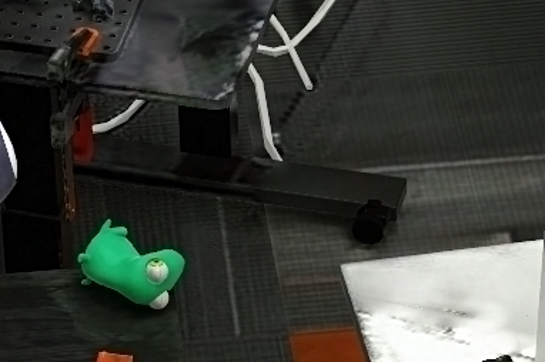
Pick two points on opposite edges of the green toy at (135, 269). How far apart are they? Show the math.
Actual size: about 11.6 cm
Edge pixels: (87, 248), (172, 286)
Apparent size = sqrt((172 - 87)^2 + (286 - 248)^2) = 93 px
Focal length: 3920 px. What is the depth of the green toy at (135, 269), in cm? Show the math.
Distance = focal length * actual size / apparent size = 3920 * 11.6 / 93 = 488.9 cm
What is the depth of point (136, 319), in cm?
476.0
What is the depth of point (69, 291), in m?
4.808
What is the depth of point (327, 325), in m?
5.856
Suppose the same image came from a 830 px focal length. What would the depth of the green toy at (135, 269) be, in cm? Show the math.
Distance = focal length * actual size / apparent size = 830 * 11.6 / 93 = 103.5 cm
